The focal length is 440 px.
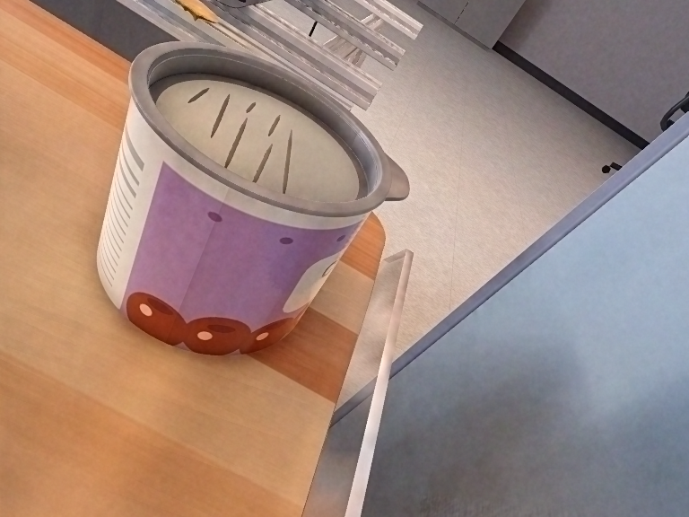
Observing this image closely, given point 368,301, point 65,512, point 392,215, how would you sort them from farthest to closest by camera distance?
point 392,215 > point 368,301 > point 65,512

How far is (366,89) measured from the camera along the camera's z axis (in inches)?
13.26

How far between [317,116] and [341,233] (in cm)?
5.0

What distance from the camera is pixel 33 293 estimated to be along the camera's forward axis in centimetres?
10.7

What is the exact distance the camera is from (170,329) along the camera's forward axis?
11.1 centimetres

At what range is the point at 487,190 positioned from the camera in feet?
6.00

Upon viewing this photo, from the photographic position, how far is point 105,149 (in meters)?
0.15

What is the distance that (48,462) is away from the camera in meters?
0.09

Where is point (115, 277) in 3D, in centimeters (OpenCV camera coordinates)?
(-5.7, 0.5, 11.0)

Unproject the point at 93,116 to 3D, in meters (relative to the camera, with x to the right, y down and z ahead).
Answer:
(-0.091, -0.051, 0.161)

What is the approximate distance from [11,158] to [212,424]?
0.324 ft

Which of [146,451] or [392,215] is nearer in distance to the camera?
[146,451]

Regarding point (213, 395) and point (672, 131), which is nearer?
point (213, 395)

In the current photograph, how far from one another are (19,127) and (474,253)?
4.435ft

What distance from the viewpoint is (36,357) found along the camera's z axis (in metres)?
0.10

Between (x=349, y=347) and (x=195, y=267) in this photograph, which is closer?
(x=195, y=267)

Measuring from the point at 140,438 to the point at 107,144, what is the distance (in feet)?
0.34

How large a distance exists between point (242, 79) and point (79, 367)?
3.38 inches

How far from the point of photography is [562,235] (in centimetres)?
30.2

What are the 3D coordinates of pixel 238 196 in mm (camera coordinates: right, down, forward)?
(-20, -12, 85)

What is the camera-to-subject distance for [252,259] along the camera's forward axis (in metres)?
0.10

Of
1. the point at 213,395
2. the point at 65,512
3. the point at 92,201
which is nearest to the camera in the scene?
the point at 65,512

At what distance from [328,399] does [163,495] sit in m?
0.05
